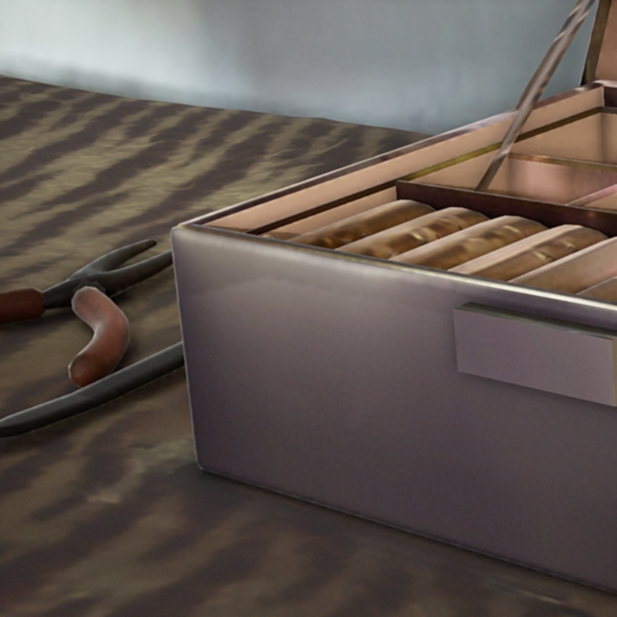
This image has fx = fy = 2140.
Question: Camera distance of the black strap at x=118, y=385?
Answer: About 508mm

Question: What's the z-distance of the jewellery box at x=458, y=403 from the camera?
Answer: About 399mm

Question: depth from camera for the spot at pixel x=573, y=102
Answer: About 529mm

